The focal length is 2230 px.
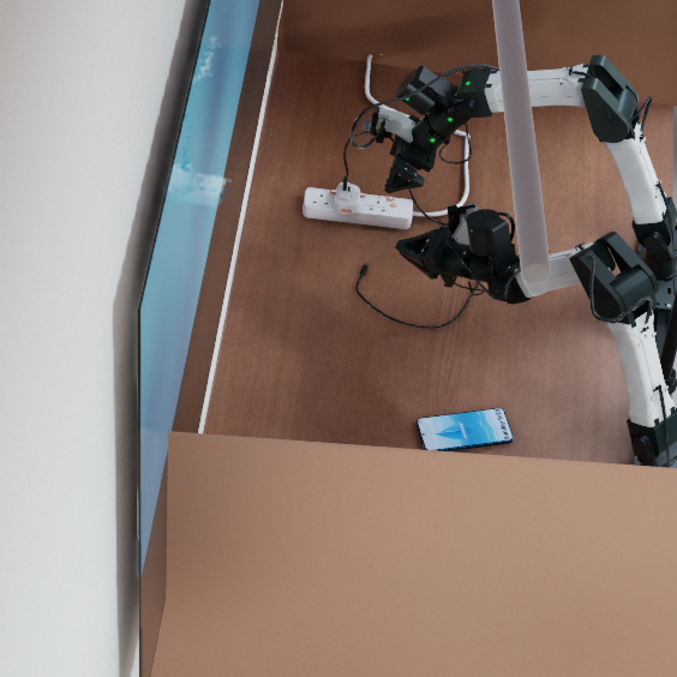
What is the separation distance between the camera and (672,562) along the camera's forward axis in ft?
9.791

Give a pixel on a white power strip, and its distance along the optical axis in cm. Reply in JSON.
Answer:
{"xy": [401, 213], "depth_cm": 414.5}

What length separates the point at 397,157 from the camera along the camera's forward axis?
13.033 ft

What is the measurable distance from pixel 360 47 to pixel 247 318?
743 millimetres

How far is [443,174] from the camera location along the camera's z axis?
4.264 m

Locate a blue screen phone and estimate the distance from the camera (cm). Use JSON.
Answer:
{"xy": [496, 433], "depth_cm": 382.6}

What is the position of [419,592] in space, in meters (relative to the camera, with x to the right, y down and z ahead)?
(0.112, 0.350, 3.072)

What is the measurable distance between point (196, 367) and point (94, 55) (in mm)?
1165

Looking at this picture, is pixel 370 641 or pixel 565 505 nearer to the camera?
pixel 565 505

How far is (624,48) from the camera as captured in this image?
14.271 ft

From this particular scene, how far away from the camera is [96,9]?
200.6cm

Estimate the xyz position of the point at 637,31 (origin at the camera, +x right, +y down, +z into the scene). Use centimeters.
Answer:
(58.1, -59.5, 431.5)

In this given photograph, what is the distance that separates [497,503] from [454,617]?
266mm

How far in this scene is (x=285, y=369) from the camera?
3908 mm

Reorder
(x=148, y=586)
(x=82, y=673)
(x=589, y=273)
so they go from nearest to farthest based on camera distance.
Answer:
(x=82, y=673), (x=148, y=586), (x=589, y=273)

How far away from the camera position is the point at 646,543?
116.42 inches

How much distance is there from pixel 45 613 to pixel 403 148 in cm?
195.2

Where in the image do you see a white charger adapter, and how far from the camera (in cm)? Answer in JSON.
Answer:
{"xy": [343, 205], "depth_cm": 411.7}

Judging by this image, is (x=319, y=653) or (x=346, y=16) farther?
(x=346, y=16)

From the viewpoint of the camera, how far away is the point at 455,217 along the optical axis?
386.4 centimetres
